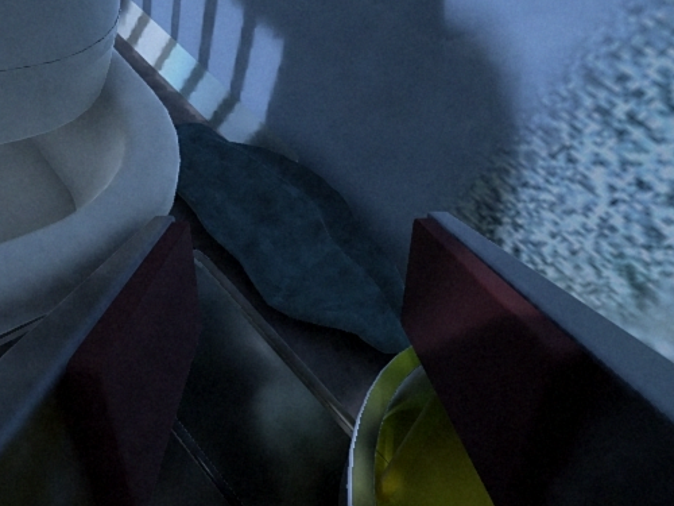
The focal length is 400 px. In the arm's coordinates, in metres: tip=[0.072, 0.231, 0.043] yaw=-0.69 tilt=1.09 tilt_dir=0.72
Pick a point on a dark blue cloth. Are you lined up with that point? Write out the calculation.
Dark blue cloth: pixel (281, 201)
Going straight down, the gripper lands at: (245, 370)
Offset right in the picture ≈ 0.008 m
Offset up in the picture ≈ 0.060 m
Picture right, in the arm's axes = (cos(yaw), sin(yaw)) = (cos(-0.69), sin(-0.69)) = (0.771, -0.637)
Picture up, in the arm's axes = (-sin(yaw), cos(yaw)) = (0.637, 0.771)
Move = offset right * picture right + offset up * picture up = 0.008 * (0.771, -0.637) + 0.060 * (0.637, 0.771) = (0.044, 0.041) m
New position = tip + move = (0.072, 0.231) + (0.044, 0.041) = (0.116, 0.272) m
Length of the move = sqrt(0.044^2 + 0.041^2) = 0.060 m
Lined up (within 0.02 m)? 0.060 >= 0.02, so no
